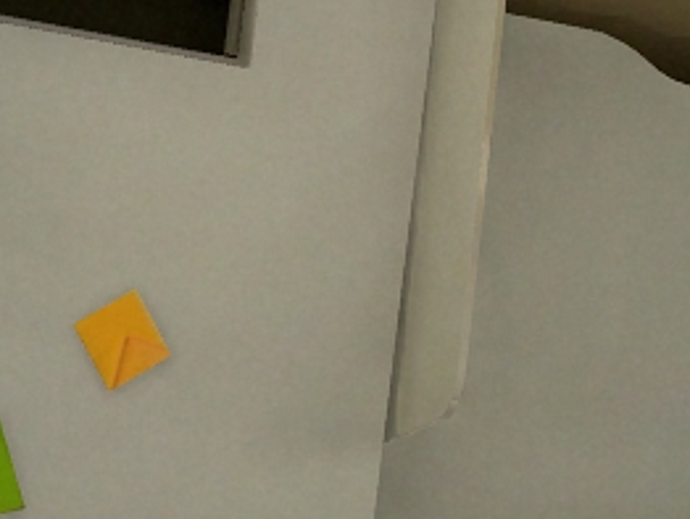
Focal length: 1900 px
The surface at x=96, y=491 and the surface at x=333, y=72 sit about 0.52 m from each other.
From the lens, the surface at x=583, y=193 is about 2.25 m away.
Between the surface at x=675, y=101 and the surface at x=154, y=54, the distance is 0.66 m.
